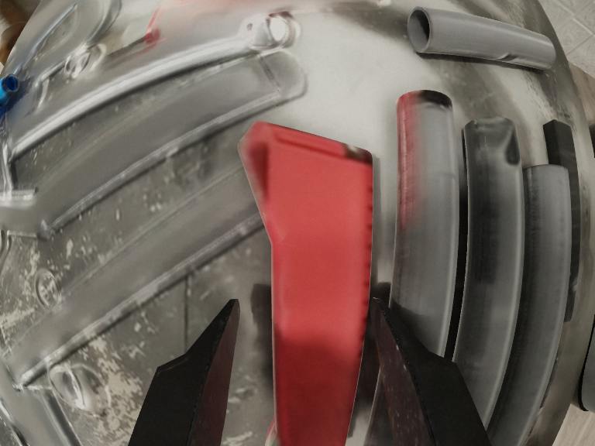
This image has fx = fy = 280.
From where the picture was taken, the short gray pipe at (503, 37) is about 82 mm away.
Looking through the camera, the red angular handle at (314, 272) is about 74 mm away.
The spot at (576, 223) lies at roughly 85 mm from the camera.
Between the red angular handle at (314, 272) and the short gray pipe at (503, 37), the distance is 135 mm.
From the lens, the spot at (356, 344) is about 73 mm away.
